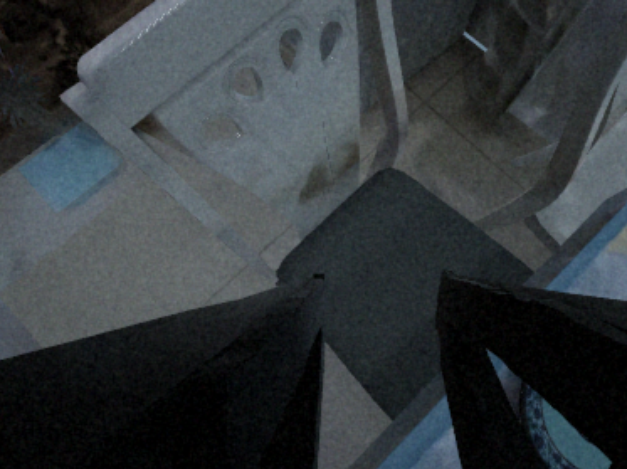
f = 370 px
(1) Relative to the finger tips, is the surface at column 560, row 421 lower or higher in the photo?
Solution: In the photo, the surface at column 560, row 421 appears lower than the finger tips.
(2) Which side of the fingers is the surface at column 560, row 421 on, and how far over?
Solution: For the surface at column 560, row 421: 207mm to the right.
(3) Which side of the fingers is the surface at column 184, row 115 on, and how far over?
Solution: For the surface at column 184, row 115: 183mm to the left.
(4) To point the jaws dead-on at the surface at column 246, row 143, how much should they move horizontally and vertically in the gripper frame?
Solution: It's 142mm to the left and 23mm down in the gripper's frame.
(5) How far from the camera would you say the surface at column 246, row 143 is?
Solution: Close to 486mm.
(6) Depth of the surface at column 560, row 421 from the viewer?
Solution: Depth: 380mm.
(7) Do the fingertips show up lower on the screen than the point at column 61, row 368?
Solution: No.
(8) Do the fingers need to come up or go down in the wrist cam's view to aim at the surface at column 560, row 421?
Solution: Down, as the camera sees it.
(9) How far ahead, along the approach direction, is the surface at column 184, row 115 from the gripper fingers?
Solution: 339mm or so.
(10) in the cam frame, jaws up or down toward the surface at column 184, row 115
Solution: Up from the camera's view.
